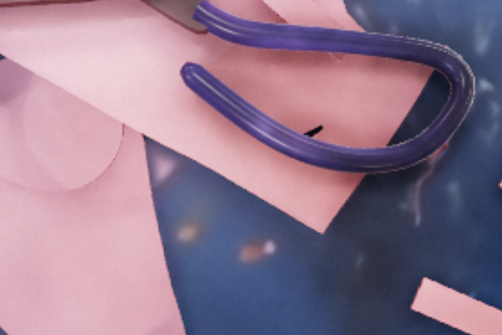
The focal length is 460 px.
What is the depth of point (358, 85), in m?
0.165
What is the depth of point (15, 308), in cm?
15.8
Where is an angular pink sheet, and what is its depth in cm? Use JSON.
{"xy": [56, 258], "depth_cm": 15.9}
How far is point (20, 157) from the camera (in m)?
0.156
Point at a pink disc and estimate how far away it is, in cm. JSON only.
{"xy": [4, 126], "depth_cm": 15.5}
